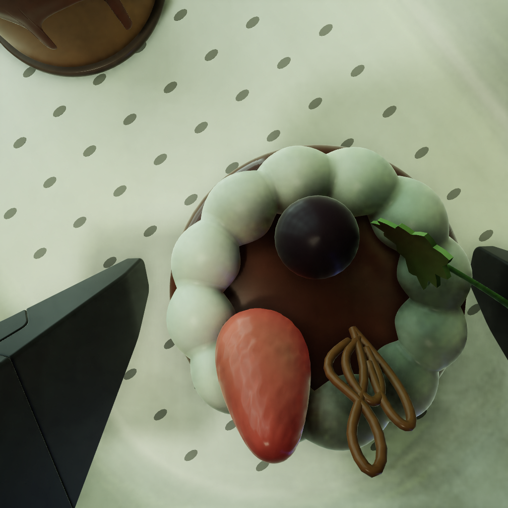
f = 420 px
Getting the TCP in line with the surface at 159,304 takes 45 millimeters left and 21 millimeters down.
The lateral correction needed for the surface at 132,245 is to the left.
The remaining forward travel before the fingers are even with the surface at 132,245 is 23 millimeters.
In the eye-in-hand camera, the up/down gap between the gripper's aim and the surface at 227,65 is 48 millimeters up.
Counting only the direction the gripper points, the surface at 159,304 is ahead of the jaw tips by 14 millimeters.
Counting only the direction the gripper points, the surface at 227,65 is ahead of the jaw tips by 49 millimeters.
